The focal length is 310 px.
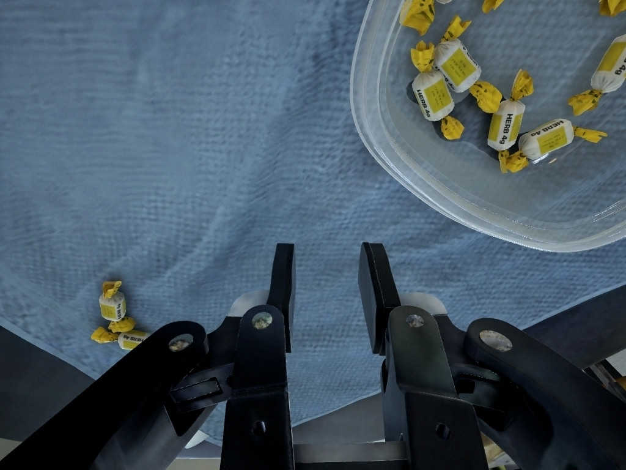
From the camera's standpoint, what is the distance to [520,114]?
0.165 metres

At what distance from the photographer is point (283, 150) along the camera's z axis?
0.188 metres

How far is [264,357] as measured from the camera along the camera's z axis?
0.074 meters

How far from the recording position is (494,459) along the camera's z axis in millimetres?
410

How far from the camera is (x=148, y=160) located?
0.191 m

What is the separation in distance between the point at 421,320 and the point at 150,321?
244 millimetres

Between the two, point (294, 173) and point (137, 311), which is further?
point (137, 311)

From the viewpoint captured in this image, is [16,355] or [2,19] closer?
[2,19]

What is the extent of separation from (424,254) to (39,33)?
0.255 metres

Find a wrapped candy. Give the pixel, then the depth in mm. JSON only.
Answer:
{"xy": [511, 117], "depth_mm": 164}

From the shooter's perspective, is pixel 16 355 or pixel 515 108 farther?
pixel 16 355

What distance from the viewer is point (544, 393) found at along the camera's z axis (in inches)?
2.58

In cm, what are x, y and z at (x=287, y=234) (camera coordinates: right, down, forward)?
(-1.8, 0.0, 21.8)

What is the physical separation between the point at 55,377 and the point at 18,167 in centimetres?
21.9

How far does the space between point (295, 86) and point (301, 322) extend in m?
0.178

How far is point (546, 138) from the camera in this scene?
173 millimetres

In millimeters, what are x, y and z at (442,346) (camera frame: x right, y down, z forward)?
(31, 27, 76)

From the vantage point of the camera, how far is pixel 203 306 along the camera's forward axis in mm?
247
